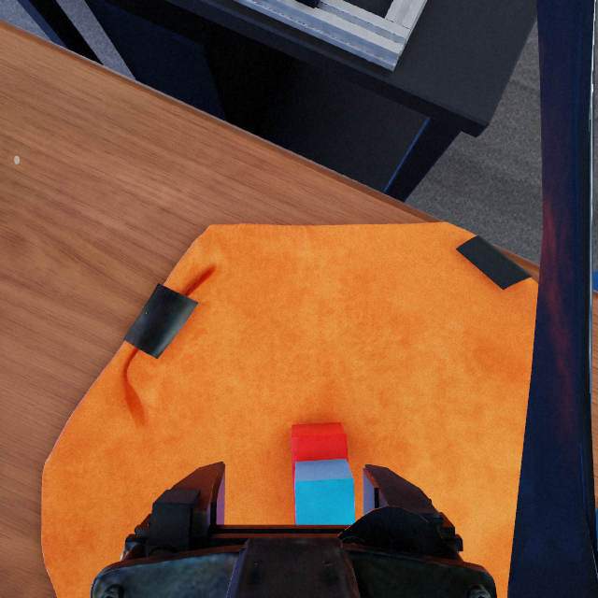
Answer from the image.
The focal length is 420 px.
Taking depth into account, what's the distance between pixel [182, 134] and the red block located at [311, 439]?
(a) 1.491 m
(b) 0.386 m
(c) 0.759 m
(d) 0.197 m
Answer: d
Answer this for the image: pixel [182, 134] closer to the camera than the red block located at [311, 439]?
(a) No
(b) Yes
Answer: a
Would you say pixel [111, 27] lies more than 0.3 m from where the camera is?
(a) No
(b) Yes
Answer: b
